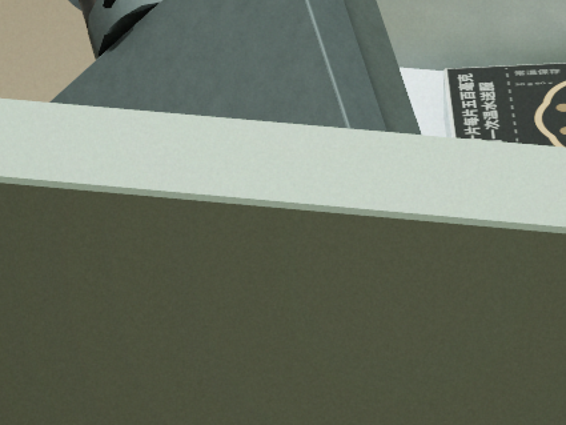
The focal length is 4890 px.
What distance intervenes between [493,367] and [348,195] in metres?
0.029

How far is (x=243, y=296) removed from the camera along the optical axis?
62.8 centimetres

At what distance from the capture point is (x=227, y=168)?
0.627m

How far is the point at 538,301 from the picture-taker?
619 mm

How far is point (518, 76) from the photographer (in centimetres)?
177.5

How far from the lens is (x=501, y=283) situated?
619 mm

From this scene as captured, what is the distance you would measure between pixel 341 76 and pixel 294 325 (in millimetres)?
700

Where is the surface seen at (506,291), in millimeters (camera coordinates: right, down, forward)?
(28, 10, 619)

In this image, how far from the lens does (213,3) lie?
53.89 inches

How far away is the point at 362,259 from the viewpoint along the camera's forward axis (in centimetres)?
62.1

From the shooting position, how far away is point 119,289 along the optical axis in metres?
0.632

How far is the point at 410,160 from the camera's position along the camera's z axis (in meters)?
0.627

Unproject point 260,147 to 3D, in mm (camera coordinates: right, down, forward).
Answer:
(-3, -8, 631)

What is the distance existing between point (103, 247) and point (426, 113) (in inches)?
46.10

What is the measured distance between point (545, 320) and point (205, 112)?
73.9 cm

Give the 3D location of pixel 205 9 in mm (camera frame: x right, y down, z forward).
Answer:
(-22, -57, 1370)
